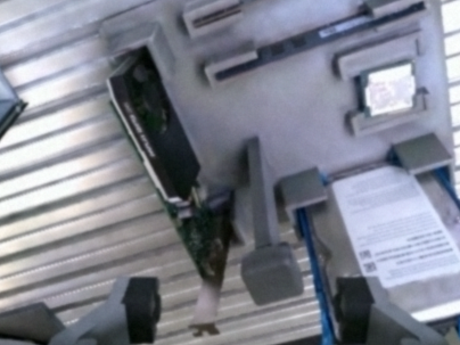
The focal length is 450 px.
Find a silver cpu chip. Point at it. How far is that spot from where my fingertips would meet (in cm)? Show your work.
Where the fingertips would meet: at (247, 289), depth ≈ 17.0 cm
Silver cpu chip: at (400, 88), depth ≈ 31.8 cm
Forward = object depth − fingertip depth = 31.8 − 17.0 = 14.8 cm
Right of the fingertips ≈ 10.8 cm
Down from the fingertips ≈ -10.6 cm
Total distance = √(forward² + right² + down²) = √(14.8² + 10.8² + (-10.6)²) = 21.2 cm
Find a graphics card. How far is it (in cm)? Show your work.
Position in the image: (137, 85)
Edges: (132, 55), (219, 298)
Size in pixels = √((219 − 132)² + (298 − 55)²) = 258 px
Physical size ≈ 16.8 cm
Distance from the camera = focal length × physical size ÷ size in pixels = 450 × 16.8 ÷ 258 = 29.3 cm
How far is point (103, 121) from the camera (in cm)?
34.7
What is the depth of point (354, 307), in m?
0.15
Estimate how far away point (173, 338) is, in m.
0.51
